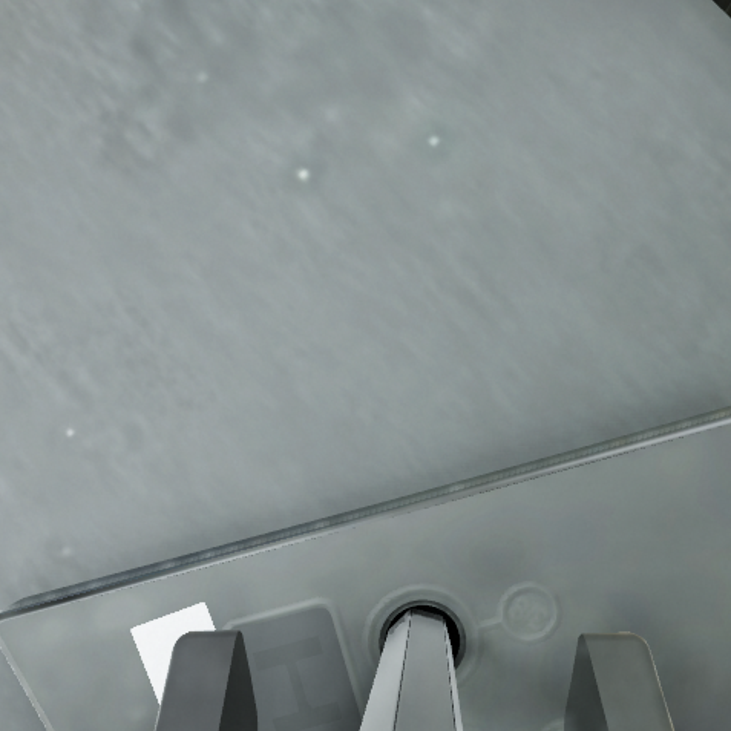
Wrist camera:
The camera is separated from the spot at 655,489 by 13.7 cm.
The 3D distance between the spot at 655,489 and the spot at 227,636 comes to 7.3 cm.
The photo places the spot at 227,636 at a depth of 9.8 cm.
